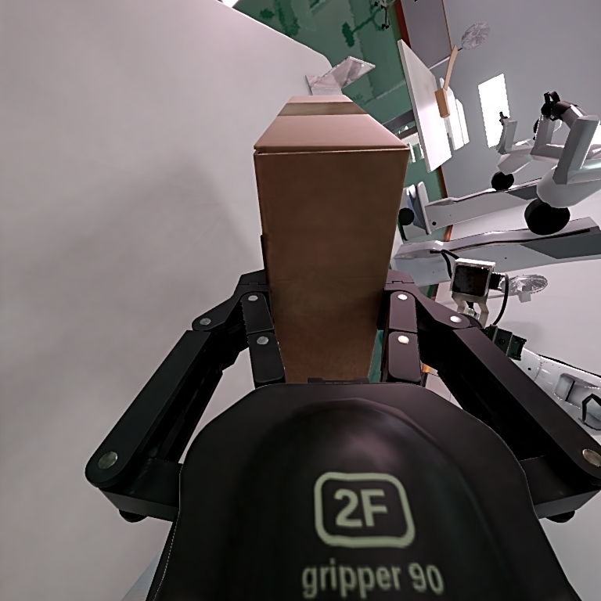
**Question:** How far does point <300, 563> sit from the card stand at <334, 79> (inches)? Roughly is fine.
**Answer:** approx. 34 inches

**Question:** From the camera's point of view, is point <399, 415> or the card stand at <334, 79> farther away?
**Answer:** the card stand at <334, 79>

**Question:** Along the viewing direction, how far away is the small brown cardboard box at <314, 281> (inches)? Roughly is fine.
**Answer:** approx. 5 inches

**Question:** Point <278, 235> — depth (inches)? Roughly is fine.
**Answer:** approx. 5 inches

**Question:** What's the distance from my viewpoint to point <477, 351> (inches)? Roughly is fine.
**Answer:** approx. 4 inches

**Question:** What is the distance between the camera and point <340, 114> (inches)? Roughly is fine.
**Answer:** approx. 6 inches

**Question:** Tell me the distance from the viewpoint to point <152, 127>. In inches, please. Roughly is fine.
**Answer:** approx. 13 inches

**Question:** Estimate how far from the lens point <300, 563> is. In inches, please. Roughly is fine.
**Answer:** approx. 2 inches

